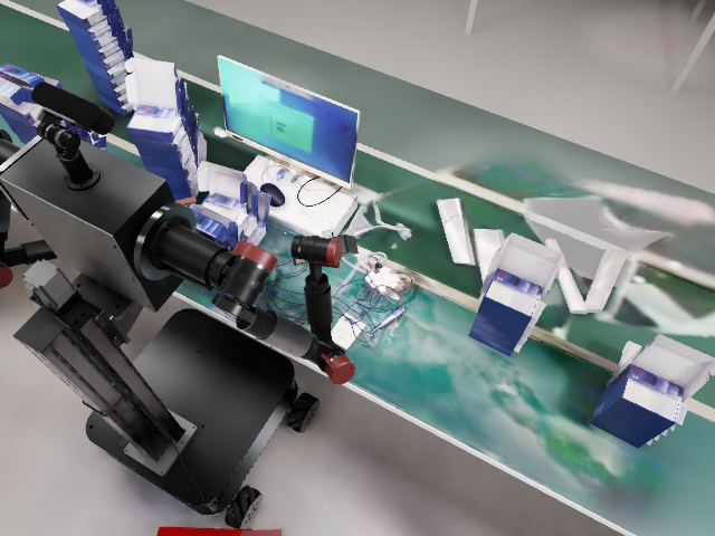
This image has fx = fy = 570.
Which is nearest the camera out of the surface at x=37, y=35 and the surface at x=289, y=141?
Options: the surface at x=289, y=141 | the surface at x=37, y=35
the surface at x=289, y=141

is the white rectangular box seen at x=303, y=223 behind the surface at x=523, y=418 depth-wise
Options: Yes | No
Yes

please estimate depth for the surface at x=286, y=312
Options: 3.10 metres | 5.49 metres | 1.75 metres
1.75 metres

